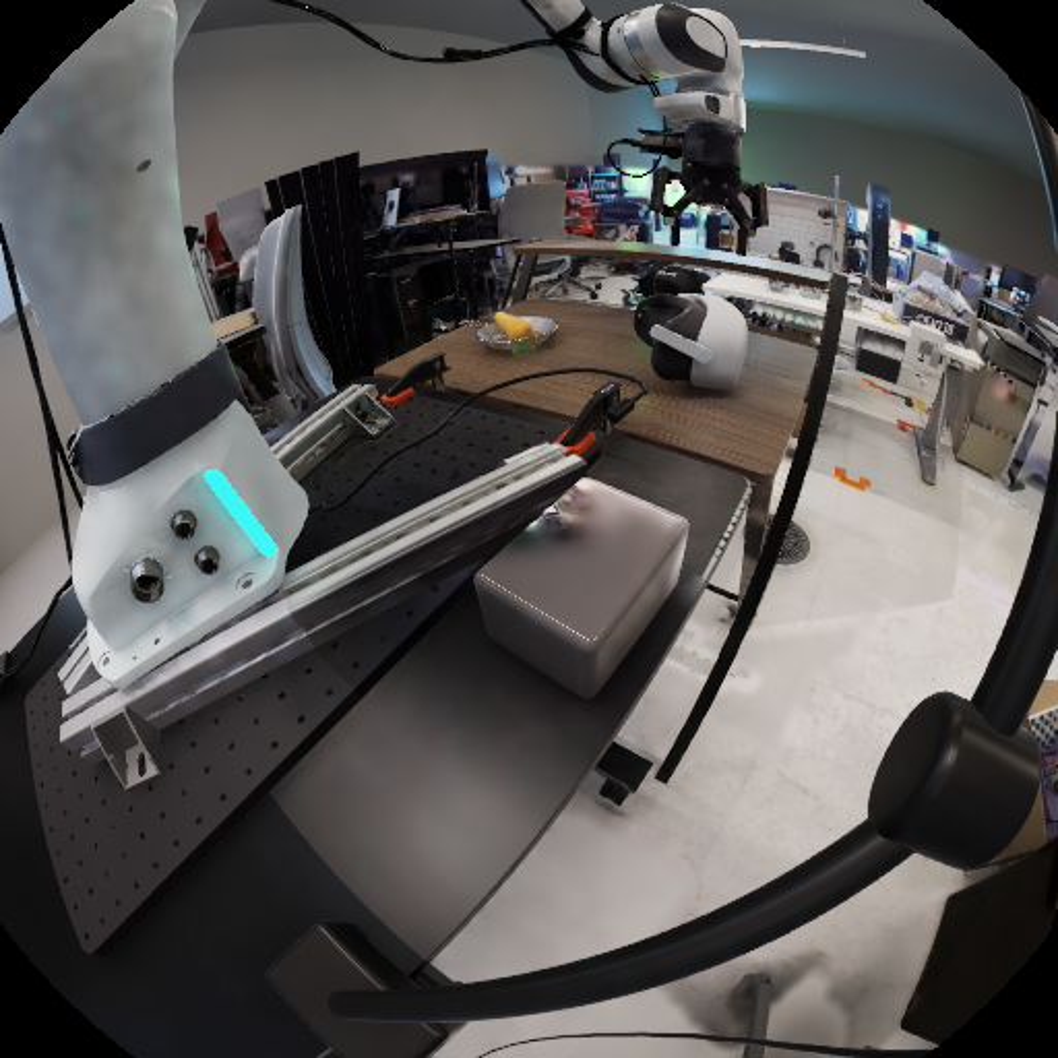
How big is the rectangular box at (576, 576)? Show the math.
Actual span ~ 12.1 cm
Opposite edges: (520, 656), (635, 496)
Apparent span = sqrt((635 - 520)**2 + (656 - 496)**2) = 197 px
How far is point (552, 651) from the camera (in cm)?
23.3
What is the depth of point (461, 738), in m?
0.239
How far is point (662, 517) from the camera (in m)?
0.265
